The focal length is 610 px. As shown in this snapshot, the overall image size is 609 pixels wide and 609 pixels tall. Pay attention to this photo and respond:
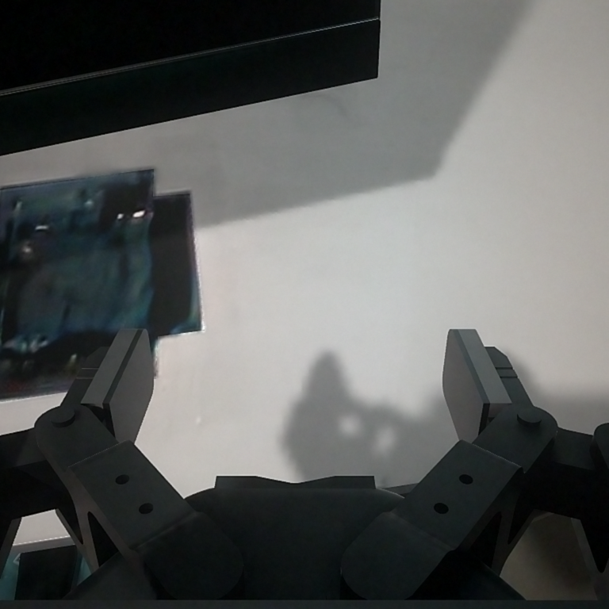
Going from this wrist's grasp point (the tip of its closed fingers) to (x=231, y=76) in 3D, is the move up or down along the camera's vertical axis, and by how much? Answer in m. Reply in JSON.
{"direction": "up", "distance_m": 0.100}

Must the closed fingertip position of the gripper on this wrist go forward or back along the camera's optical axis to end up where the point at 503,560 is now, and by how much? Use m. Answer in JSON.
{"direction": "back", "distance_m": 0.055}

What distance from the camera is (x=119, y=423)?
0.147 m

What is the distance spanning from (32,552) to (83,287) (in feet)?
2.426

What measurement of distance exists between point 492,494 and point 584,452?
0.036 meters

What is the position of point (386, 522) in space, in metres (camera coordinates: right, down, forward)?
(0.013, 0.035, 0.098)

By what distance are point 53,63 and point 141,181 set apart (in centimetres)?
19.6

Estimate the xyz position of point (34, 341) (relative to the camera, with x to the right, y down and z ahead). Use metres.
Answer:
(-0.158, 0.022, 0.360)

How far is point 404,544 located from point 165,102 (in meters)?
0.198

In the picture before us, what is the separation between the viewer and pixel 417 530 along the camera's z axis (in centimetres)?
9.8

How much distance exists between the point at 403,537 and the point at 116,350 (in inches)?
3.69

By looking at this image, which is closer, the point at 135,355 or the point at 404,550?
the point at 404,550

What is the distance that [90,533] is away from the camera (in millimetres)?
116

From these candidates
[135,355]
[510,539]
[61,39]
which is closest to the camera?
[510,539]

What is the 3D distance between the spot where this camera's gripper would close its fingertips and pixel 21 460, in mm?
81

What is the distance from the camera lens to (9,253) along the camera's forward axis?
0.388 meters

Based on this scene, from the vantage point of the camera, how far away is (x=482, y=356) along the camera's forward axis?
15.7 centimetres

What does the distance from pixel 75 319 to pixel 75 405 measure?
0.245 metres

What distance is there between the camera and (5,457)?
13.0cm

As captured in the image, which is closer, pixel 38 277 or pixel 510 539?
pixel 510 539

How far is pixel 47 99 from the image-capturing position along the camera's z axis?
0.742 feet

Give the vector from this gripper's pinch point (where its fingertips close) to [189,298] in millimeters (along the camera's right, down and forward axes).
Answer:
(-68, -16, 190)

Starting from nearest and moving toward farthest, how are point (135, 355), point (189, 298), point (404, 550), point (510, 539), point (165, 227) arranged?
point (404, 550)
point (510, 539)
point (135, 355)
point (189, 298)
point (165, 227)

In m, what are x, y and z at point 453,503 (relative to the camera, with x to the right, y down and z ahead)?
(0.026, 0.034, 0.105)

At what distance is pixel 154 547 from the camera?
0.308 ft

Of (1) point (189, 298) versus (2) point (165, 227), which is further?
(2) point (165, 227)

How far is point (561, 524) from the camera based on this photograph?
3.342ft
